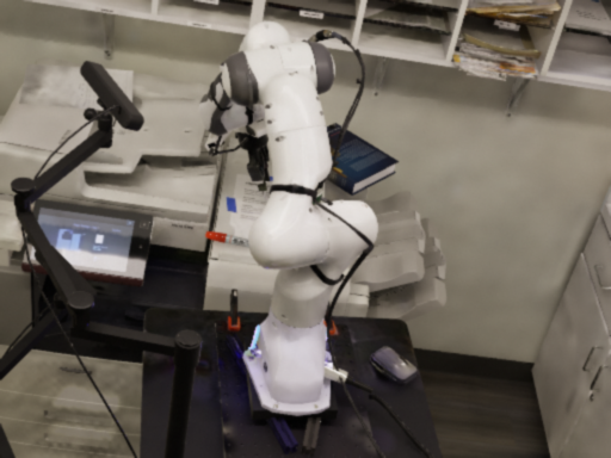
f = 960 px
How much is the distance from the cabinet door @ x=573, y=372 to the case @ x=396, y=366? Report lengths in feet.
4.1 feet.
Figure out whether point x=215, y=365 or the cabinet door @ x=573, y=372 is nearer the camera.
Point x=215, y=365.
How much distance separates the camera from the case @ x=396, y=366? Report lengths in feet.
6.8 feet.
Depth ordering question: point x=102, y=215 in front of point x=433, y=444 relative to the camera? Write 1 for yes and 0 for no.
0
How far is point x=118, y=37 from where the picture was taken? Report lengths in feet.
9.1 feet.
